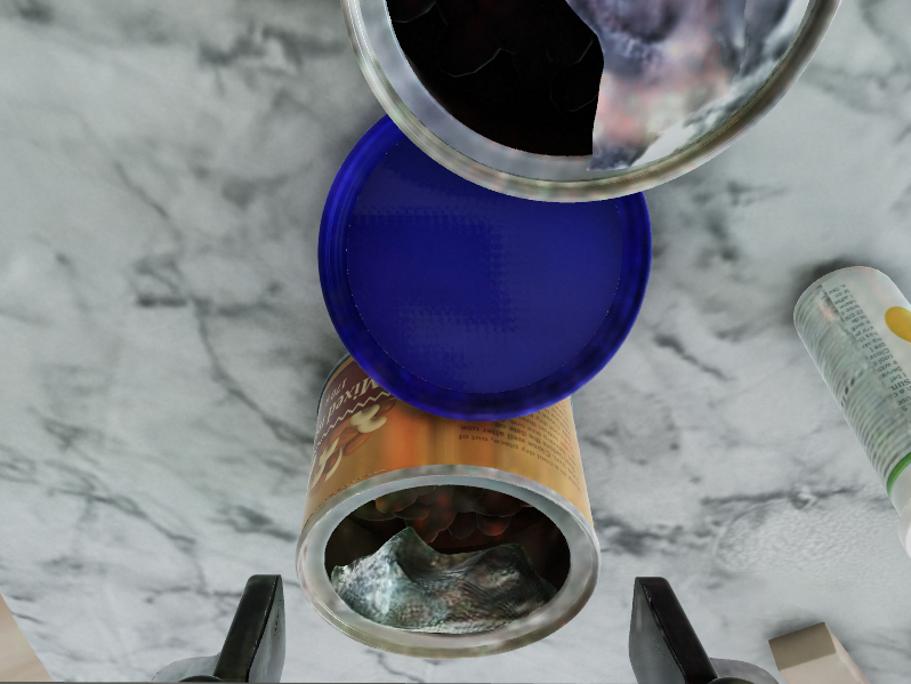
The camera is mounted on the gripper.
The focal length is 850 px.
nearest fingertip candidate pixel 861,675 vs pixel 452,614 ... pixel 452,614
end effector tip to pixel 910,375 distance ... 5 inches
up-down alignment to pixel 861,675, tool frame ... down 5 inches
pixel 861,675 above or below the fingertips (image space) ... below
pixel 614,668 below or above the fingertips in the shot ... below
